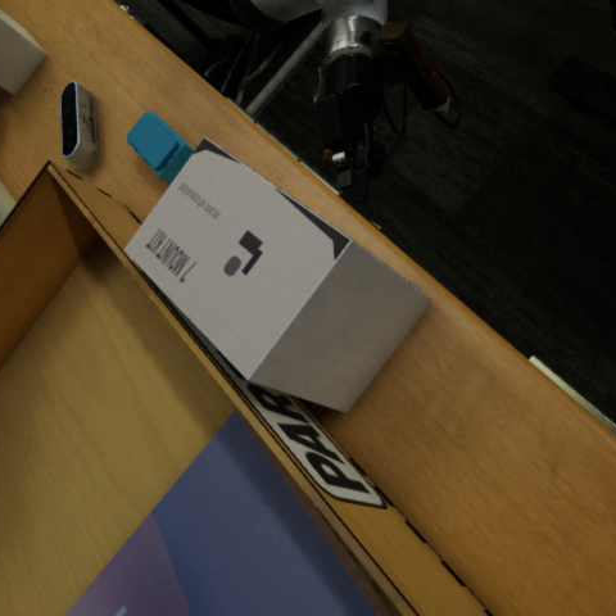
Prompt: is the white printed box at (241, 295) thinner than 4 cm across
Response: No

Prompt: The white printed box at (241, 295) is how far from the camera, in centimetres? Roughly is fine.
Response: 33 cm

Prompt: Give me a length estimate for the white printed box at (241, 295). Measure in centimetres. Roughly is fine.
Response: 16 cm

